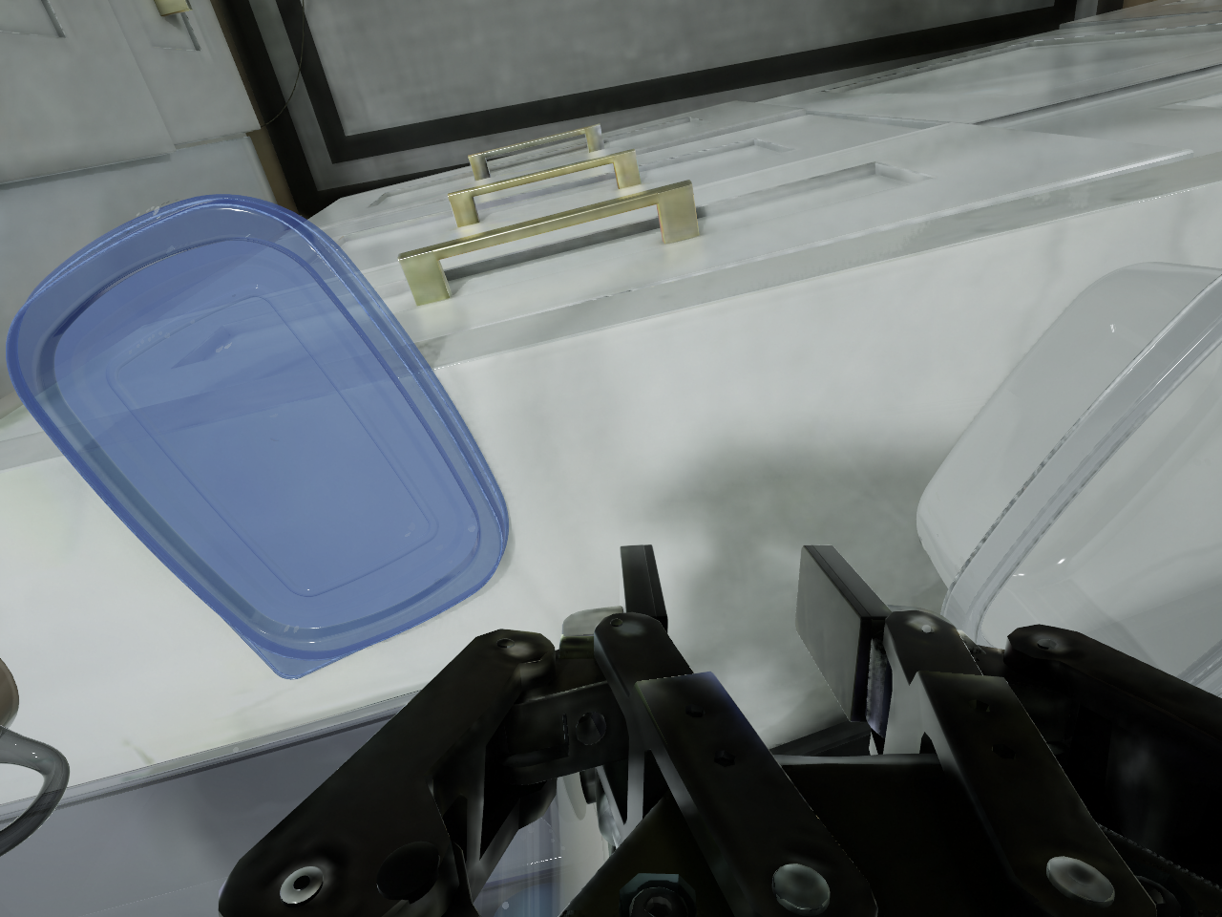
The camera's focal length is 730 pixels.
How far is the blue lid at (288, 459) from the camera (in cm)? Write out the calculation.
Real size ~ 15.7 cm
Endpoints: (107, 232), (420, 623)
Size in pixels = sqrt((420 - 107)**2 + (623 - 232)**2) = 501 px
Distance = focal length * real size / size in pixels = 730 * 15.7 / 501 = 22.9 cm
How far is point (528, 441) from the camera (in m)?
0.25
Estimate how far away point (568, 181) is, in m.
0.63
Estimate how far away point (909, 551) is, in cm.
29.3
